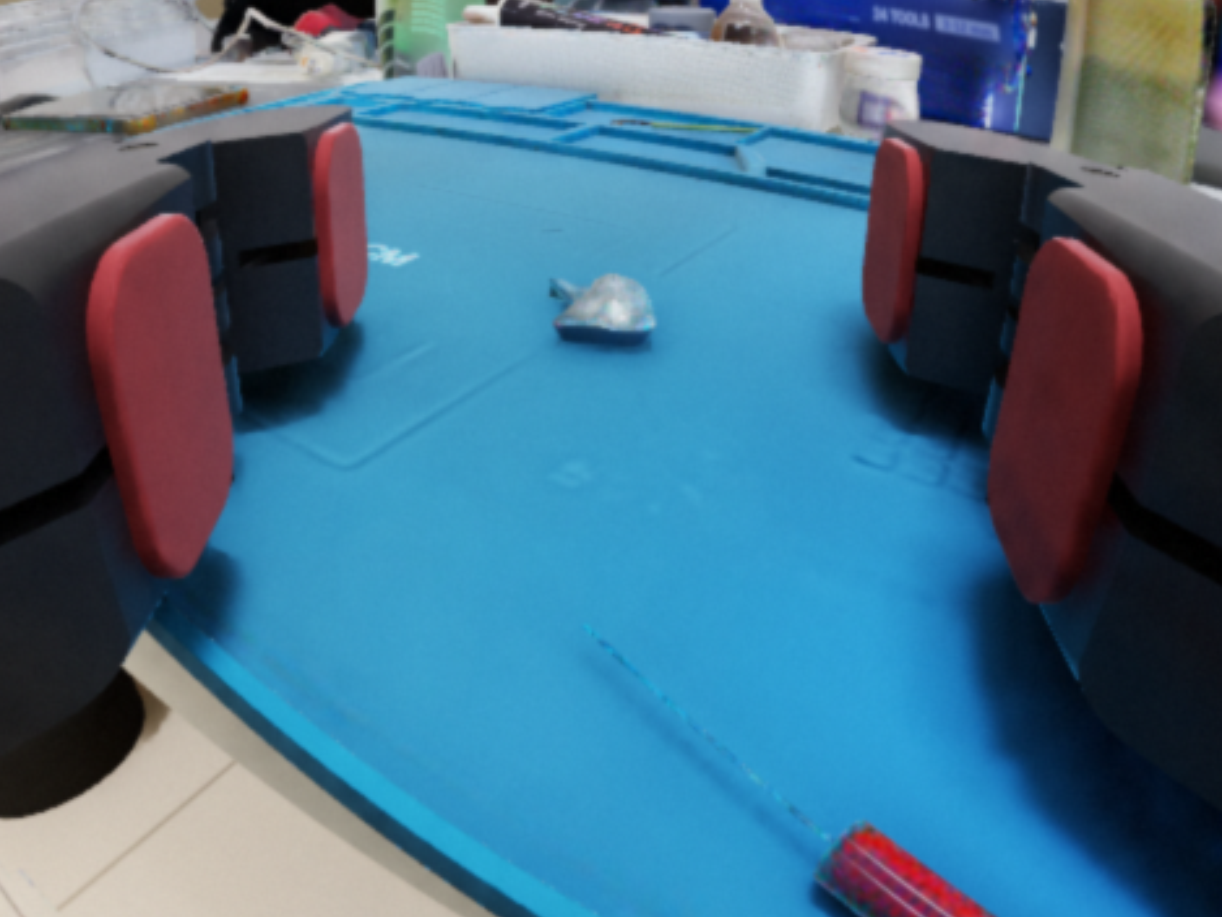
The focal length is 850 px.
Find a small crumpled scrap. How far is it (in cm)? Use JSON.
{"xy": [595, 316], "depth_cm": 16.4}
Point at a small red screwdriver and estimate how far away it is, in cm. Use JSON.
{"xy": [915, 910], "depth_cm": 5.7}
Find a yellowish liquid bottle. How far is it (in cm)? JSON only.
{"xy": [1111, 63], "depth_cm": 27.5}
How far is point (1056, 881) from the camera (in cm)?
6.3
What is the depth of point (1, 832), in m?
0.796
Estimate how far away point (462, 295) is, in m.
0.190
